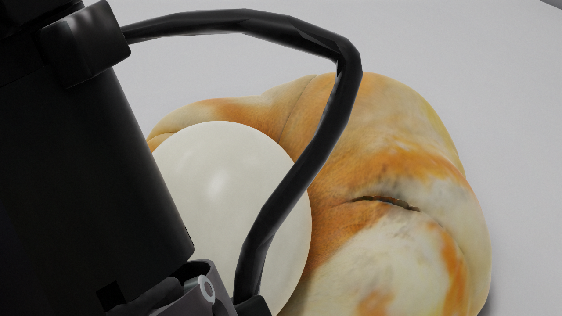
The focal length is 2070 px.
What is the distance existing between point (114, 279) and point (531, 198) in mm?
304

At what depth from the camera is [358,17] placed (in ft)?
2.263

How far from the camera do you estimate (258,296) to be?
35.0cm

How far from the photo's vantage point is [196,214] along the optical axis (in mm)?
504

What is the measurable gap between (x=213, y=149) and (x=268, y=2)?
0.623 ft

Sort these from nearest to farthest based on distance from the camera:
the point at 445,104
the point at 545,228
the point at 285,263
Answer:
the point at 285,263
the point at 545,228
the point at 445,104

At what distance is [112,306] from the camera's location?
32.1 centimetres

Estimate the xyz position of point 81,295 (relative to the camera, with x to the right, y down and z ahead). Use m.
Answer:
(-0.030, 0.021, 0.315)

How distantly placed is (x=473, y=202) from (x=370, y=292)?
0.046 meters

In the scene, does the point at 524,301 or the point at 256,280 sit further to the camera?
the point at 524,301

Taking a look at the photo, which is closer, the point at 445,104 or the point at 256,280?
the point at 256,280

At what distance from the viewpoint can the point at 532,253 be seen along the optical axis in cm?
58.3

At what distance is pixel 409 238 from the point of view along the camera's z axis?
53.3 cm

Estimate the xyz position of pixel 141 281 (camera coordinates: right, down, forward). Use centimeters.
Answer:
(-2.2, 1.9, 32.1)

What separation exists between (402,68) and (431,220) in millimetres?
135

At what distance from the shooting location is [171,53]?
0.668 metres

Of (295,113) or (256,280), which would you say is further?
(295,113)

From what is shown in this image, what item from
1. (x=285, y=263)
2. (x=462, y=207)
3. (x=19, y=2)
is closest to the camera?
(x=19, y=2)

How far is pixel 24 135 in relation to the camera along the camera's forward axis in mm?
312

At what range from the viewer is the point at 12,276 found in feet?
1.023

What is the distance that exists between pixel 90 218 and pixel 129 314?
0.021m

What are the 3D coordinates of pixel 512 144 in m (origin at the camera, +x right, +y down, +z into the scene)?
(0.070, -0.004, 0.629)
